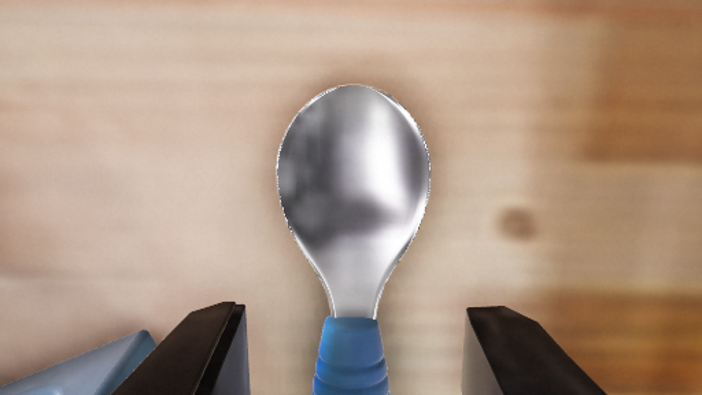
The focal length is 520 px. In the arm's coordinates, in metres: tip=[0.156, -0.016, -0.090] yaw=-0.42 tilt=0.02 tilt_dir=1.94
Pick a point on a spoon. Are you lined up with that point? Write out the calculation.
Spoon: at (329, 185)
Going straight down, the gripper lands at: (356, 336)
Gap right in the image ≈ -0.005 m
Gap up in the image ≈ 0.034 m
Image right, in the arm's axes = (cos(yaw), sin(yaw)) = (cos(-0.42), sin(-0.42)) = (0.913, -0.408)
Image up, in the arm's axes = (-sin(yaw), cos(yaw)) = (0.408, 0.913)
Move = gap right * image right + gap up * image up = -0.005 * (0.913, -0.408) + 0.034 * (0.408, 0.913) = (0.009, 0.033) m
Target = tip + move = (0.156, -0.016) + (0.009, 0.033) = (0.165, 0.017) m
Length of the move = sqrt(0.009^2 + 0.033^2) = 0.034 m
Lined up (within 0.02 m)? 0.034 >= 0.02, so no
